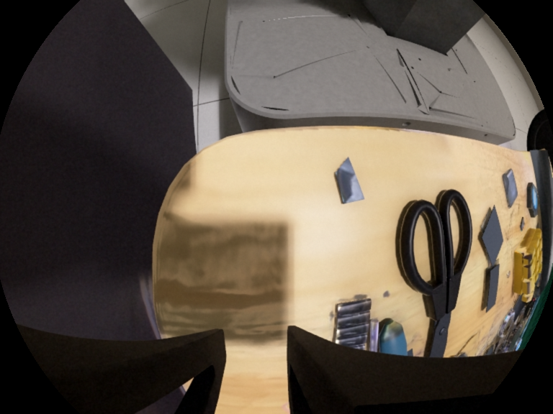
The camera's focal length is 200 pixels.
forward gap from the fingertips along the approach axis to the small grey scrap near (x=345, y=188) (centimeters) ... 2.9
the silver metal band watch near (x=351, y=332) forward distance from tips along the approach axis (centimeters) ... 3.0
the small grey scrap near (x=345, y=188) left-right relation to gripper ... right
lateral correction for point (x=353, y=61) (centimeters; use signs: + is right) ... 8.0
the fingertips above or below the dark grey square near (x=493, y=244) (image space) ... below
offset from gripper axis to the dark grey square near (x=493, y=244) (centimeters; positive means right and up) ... [18.5, 2.0]
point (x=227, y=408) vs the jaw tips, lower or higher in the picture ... lower
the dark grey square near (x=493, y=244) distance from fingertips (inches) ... 7.4
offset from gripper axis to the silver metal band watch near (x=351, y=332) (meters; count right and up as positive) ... [0.048, -0.017]
